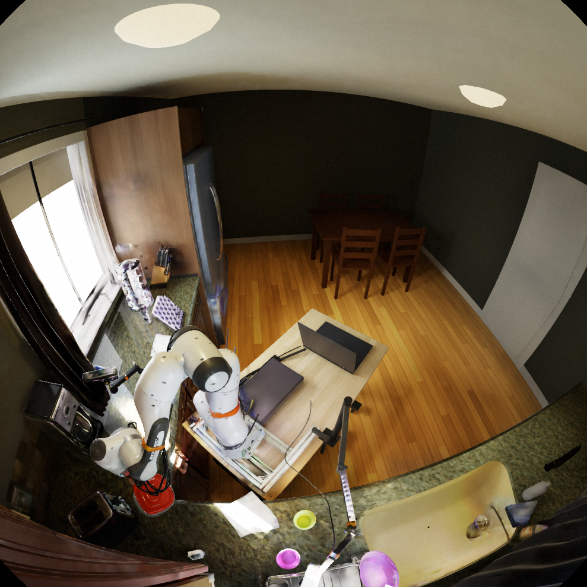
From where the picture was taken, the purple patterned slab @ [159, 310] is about 170.4 cm away.
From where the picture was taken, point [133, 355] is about 141.5 cm away.
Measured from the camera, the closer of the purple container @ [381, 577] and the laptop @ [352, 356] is the purple container.
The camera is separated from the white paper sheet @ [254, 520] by 79.2 cm.
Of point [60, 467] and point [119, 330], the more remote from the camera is point [119, 330].
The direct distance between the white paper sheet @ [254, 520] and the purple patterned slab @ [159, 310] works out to 141.0 cm.
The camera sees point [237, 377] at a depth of 77.8 cm.
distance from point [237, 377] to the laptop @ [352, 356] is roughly 72.5 cm
